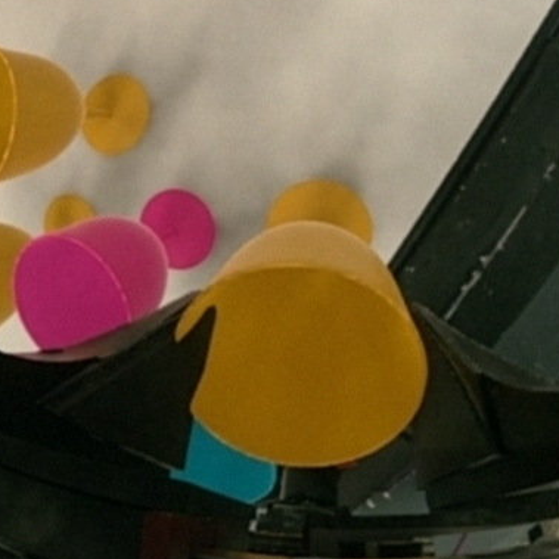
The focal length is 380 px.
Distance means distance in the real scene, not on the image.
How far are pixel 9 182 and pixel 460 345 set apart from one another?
0.441 m

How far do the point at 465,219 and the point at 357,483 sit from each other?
33.1cm

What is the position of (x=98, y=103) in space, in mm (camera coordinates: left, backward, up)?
(166, -292, 159)

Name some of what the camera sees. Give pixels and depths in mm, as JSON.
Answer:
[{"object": "yellow wine glass", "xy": [356, 360], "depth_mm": 172}, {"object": "pink wine glass", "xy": [109, 279], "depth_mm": 262}]

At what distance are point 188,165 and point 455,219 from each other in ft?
0.766

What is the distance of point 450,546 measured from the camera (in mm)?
478

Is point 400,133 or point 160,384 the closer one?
point 160,384

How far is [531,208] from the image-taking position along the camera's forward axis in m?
0.284

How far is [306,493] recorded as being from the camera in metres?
0.331

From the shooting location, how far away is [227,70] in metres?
0.277

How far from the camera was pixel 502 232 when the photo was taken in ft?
0.972

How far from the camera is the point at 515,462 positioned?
5.5cm

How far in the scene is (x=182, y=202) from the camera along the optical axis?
0.319 metres

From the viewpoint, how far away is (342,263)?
10.5 cm

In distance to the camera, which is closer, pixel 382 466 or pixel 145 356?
pixel 145 356

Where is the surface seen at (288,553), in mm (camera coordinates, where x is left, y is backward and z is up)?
(-1, -86, -76)

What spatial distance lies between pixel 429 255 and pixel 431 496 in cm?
24.8
